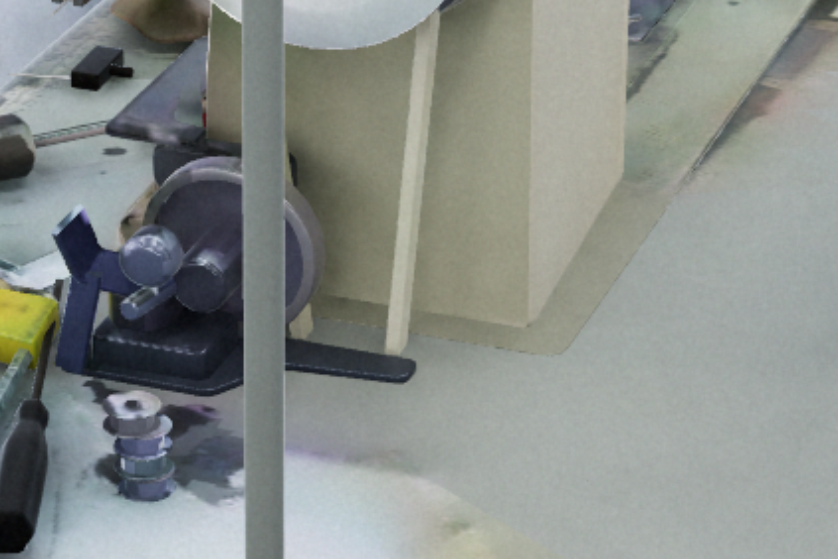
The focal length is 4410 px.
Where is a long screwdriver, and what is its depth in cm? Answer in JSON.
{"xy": [14, 163], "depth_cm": 188.1}
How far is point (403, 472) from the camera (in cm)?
167.1
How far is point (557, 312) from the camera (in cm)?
179.6
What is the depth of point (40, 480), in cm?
163.2
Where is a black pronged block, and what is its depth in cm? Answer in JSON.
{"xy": [102, 66], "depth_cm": 198.9}
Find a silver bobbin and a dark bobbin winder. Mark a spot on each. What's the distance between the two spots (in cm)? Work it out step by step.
Silver bobbin: pixel (123, 421), depth ≈ 163.1 cm
Dark bobbin winder: pixel (153, 314), depth ≈ 173.3 cm
Difference across the image ≈ 3.4 cm
Depth difference = 173.3 - 163.1 = 10.2 cm
Total distance = √(difference across the image² + depth difference²) = √(3.4² + 10.2²) = 10.8 cm
